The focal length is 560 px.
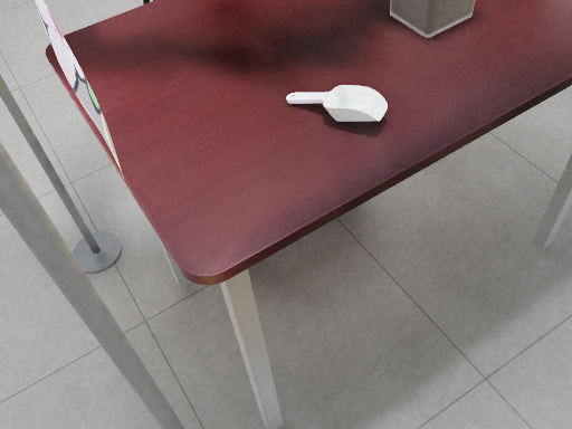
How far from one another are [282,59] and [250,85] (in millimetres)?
77

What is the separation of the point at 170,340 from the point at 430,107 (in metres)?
0.925

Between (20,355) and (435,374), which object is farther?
(20,355)

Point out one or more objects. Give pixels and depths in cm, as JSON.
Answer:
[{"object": "white plastic scoop", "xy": [346, 105], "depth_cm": 81.1}]

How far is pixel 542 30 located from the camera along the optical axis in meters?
0.896

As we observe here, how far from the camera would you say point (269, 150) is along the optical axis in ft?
2.534

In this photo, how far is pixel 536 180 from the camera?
166.3 cm

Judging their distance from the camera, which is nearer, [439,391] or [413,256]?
[439,391]

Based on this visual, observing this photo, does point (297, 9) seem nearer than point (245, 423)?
Yes

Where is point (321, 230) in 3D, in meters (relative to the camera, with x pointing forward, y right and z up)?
(1.606, 0.100, -0.046)

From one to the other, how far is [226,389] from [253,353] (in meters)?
0.428

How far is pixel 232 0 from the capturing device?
102.1 cm

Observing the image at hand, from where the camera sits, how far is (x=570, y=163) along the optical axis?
1.282 meters

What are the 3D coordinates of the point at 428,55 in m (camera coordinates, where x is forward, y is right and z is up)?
(0.878, 0.222, 0.248)

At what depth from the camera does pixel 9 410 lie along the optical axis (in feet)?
4.393

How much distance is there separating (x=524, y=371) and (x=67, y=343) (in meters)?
1.120

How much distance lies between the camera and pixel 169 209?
719mm

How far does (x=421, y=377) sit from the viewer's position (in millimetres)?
1316
